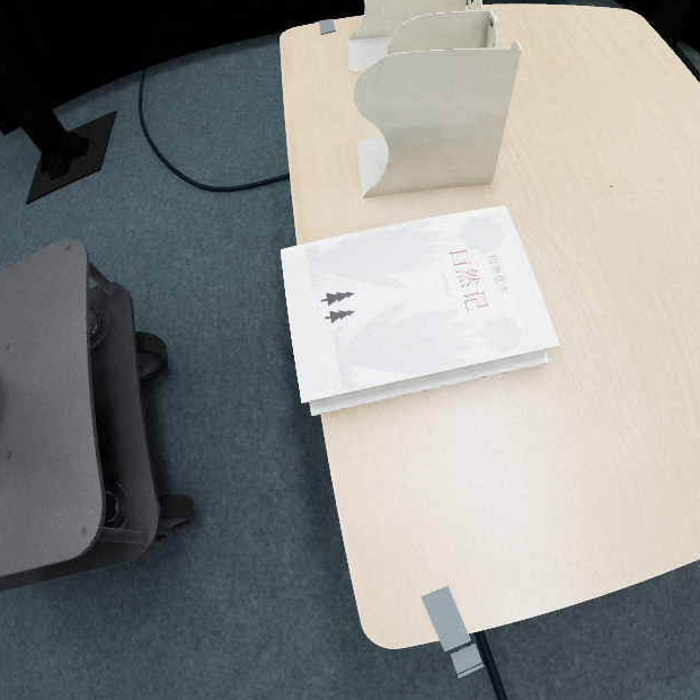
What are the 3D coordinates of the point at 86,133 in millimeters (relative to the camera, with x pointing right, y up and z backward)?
(-974, 788, -1542)

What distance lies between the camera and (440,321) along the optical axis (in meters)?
0.393

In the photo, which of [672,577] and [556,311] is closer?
[556,311]

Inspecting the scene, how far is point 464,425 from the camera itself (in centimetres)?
39.9

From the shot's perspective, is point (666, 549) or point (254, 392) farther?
point (254, 392)

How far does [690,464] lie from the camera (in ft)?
1.166

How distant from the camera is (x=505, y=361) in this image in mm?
404

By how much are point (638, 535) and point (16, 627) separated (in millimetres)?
1351

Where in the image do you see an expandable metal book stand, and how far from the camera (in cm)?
(425, 108), 39.5 cm

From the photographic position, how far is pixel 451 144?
43.7 centimetres

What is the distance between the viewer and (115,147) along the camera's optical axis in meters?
1.487

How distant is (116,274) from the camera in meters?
1.263

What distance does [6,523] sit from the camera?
0.600m

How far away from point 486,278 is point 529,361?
0.261 ft

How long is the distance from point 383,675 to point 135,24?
2033 mm

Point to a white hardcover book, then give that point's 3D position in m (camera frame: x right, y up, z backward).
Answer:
(386, 285), at (0.029, 0.053, -0.413)

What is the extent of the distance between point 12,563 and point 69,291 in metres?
0.428

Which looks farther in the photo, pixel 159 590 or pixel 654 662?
pixel 159 590

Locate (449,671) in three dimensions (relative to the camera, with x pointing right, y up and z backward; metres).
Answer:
(0.173, -0.612, -0.802)
